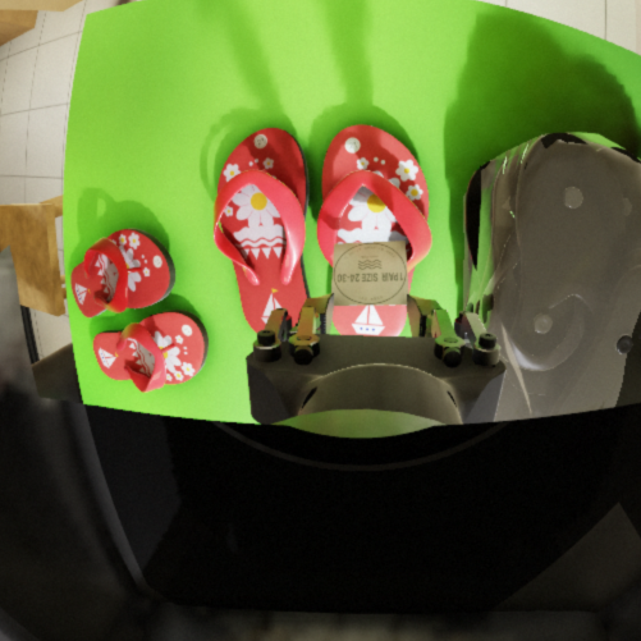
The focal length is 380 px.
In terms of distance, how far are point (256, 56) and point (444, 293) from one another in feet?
0.806

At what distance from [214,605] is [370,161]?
0.884 feet

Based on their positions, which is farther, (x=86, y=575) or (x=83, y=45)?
(x=83, y=45)

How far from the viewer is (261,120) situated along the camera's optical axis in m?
0.272

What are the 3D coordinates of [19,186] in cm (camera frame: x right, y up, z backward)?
(-140.0, 58.3, -129.7)

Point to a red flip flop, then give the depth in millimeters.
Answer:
(143, 352), 373 millimeters

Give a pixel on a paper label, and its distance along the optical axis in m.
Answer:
(353, 278), 0.244 m

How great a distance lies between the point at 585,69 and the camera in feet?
0.630

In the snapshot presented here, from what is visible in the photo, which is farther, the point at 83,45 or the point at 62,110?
the point at 62,110

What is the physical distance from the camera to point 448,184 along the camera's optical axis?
0.256 meters

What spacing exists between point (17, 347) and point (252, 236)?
29.2cm

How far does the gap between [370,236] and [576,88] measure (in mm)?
202

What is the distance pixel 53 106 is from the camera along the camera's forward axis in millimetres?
1113

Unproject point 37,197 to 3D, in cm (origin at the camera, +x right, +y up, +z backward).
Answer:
(-124.5, 50.6, -128.4)

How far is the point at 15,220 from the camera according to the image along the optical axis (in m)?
0.805

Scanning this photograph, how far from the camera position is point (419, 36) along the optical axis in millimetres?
219

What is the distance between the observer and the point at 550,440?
0.60 inches

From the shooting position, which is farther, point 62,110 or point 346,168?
point 62,110

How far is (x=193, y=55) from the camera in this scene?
0.862ft
